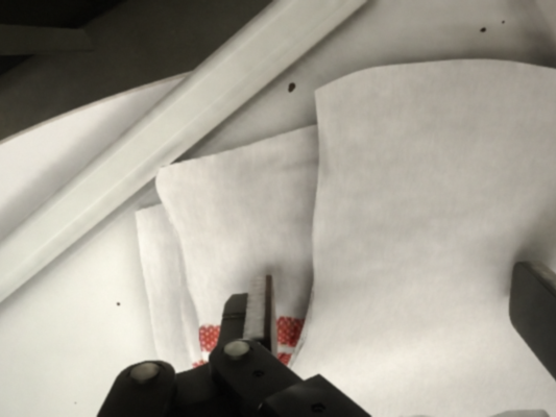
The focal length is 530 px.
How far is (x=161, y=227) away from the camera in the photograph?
0.192m

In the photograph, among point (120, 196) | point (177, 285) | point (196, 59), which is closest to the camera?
point (120, 196)

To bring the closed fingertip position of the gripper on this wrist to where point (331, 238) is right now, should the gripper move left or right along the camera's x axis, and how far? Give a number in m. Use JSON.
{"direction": "left", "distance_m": 0.020}

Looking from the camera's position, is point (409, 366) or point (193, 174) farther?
point (409, 366)

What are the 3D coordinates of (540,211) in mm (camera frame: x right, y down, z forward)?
(77, 1, 153)

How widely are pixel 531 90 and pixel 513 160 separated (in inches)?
0.82

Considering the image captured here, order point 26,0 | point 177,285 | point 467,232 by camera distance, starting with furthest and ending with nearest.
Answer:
point 26,0 > point 177,285 > point 467,232

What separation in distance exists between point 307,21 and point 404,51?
4.4cm

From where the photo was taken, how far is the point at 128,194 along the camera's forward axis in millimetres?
179

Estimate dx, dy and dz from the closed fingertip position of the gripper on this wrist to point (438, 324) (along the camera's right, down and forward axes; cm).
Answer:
(1.7, 1.3, 0.2)

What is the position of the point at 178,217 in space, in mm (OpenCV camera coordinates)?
(-30, 3, 165)

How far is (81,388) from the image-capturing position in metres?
0.217

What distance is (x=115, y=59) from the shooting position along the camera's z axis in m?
0.873

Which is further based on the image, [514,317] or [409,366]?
[409,366]

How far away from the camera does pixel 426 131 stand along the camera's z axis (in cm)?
15.1

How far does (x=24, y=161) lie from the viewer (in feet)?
0.632

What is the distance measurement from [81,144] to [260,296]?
9.3 centimetres

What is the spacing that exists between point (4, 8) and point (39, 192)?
492mm

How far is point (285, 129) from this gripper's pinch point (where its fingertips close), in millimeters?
63

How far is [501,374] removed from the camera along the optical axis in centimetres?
19.4

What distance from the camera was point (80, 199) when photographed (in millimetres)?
166

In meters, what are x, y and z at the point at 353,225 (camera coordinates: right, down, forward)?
(0.021, 0.005, 0.145)

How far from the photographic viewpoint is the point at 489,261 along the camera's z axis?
0.515ft

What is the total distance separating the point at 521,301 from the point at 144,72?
820 millimetres

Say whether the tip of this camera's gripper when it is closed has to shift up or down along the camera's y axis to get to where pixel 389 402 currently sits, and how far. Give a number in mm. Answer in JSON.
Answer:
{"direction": "down", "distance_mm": 45}

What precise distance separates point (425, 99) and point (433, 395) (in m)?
0.108

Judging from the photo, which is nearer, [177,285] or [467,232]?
[467,232]
